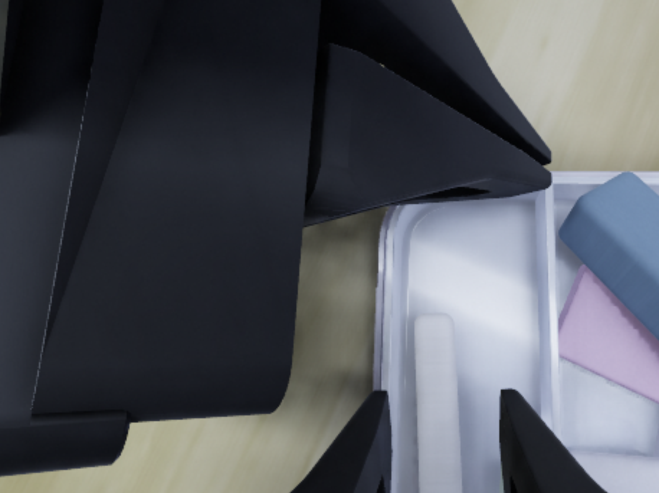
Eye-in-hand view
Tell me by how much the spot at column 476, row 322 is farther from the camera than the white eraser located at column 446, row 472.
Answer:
Close to 2.5 cm.
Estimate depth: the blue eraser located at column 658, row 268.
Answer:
That's 10.4 cm.
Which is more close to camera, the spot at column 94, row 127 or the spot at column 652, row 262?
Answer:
The spot at column 94, row 127, I think.
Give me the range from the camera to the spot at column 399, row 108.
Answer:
Depth: 7.2 cm.
